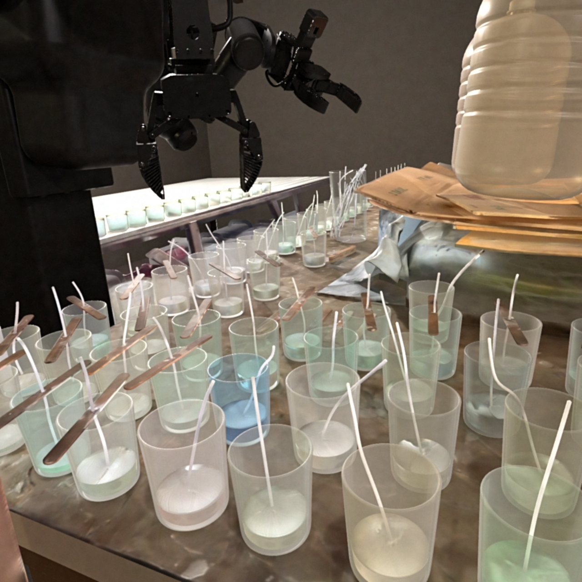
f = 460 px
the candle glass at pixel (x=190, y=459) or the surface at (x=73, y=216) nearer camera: The candle glass at pixel (x=190, y=459)
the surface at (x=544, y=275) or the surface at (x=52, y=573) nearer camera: The surface at (x=52, y=573)
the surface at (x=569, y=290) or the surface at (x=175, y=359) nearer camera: The surface at (x=175, y=359)
